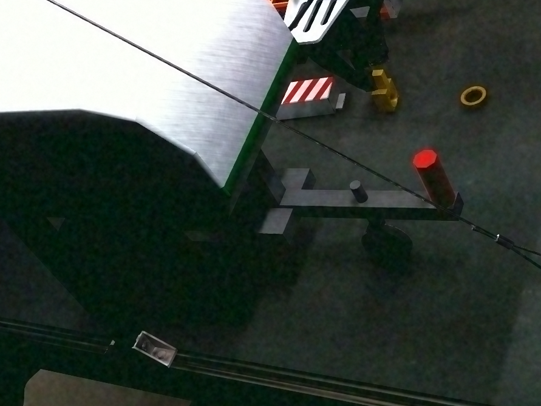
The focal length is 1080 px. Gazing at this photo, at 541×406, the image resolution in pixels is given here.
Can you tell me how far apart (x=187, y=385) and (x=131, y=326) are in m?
0.074

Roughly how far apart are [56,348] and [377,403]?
1.145 ft

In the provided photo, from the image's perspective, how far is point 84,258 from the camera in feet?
3.194

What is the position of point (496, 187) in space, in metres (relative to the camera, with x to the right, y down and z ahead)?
(0.200, -0.013, 0.954)

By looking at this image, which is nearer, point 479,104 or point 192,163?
point 192,163

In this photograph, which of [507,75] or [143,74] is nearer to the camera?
[143,74]

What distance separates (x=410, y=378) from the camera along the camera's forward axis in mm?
862

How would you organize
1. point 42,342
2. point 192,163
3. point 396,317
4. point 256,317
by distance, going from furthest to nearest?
point 42,342 > point 256,317 > point 396,317 > point 192,163

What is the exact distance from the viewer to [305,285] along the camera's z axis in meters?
0.973

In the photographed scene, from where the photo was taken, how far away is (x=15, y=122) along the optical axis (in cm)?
82.5

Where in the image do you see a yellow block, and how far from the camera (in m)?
(385, 105), 1.065 m

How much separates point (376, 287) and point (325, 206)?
90mm

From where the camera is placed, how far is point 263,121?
2.770ft

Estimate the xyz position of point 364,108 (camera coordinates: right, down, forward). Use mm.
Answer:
(95, -96, 1094)

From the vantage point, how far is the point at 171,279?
946mm

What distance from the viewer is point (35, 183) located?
0.892 m

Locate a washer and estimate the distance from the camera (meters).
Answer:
[481, 90], 1.032 meters

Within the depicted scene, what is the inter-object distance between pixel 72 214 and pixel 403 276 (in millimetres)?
289

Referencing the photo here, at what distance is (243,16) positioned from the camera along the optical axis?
841 mm
